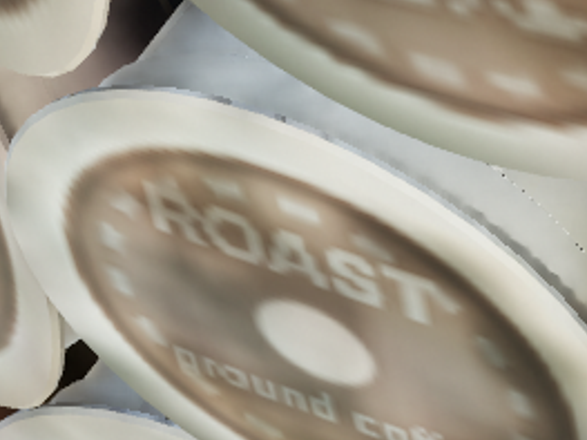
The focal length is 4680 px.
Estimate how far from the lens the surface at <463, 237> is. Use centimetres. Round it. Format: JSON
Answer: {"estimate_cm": 30}
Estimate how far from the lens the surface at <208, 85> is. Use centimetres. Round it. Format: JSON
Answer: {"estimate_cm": 31}
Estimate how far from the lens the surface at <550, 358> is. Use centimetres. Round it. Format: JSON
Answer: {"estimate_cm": 31}
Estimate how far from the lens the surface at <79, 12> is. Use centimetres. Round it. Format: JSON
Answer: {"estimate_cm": 30}
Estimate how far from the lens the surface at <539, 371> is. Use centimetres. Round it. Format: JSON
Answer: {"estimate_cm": 31}
